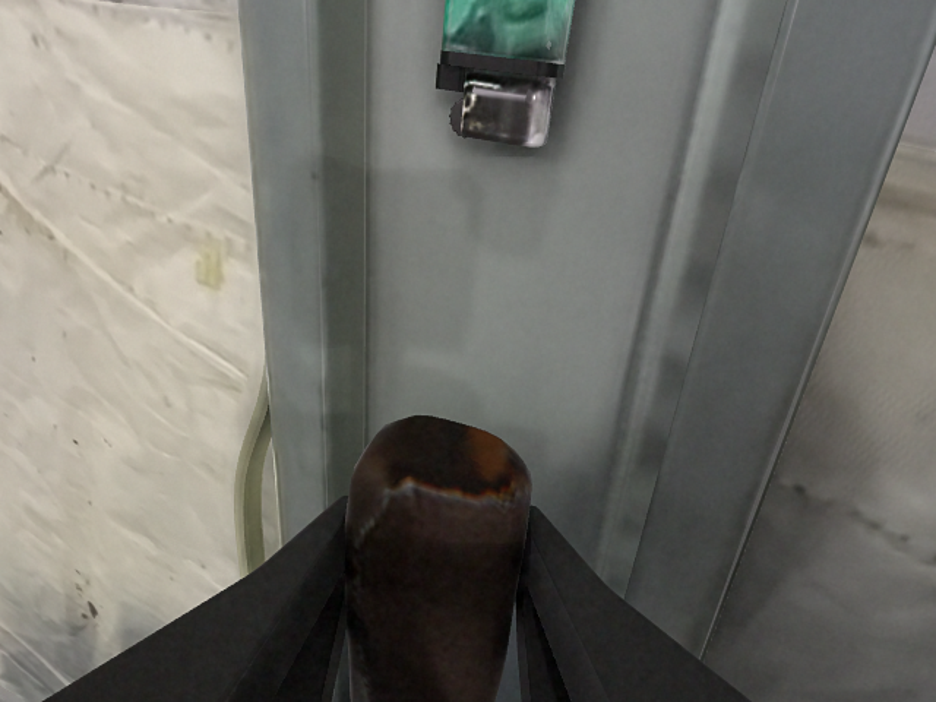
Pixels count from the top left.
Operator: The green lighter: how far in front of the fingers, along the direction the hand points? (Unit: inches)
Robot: Approximately 1.6 inches.
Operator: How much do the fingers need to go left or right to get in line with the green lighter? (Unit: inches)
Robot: Close to 0.4 inches to the right.
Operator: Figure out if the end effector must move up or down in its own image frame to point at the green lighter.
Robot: Shift up.
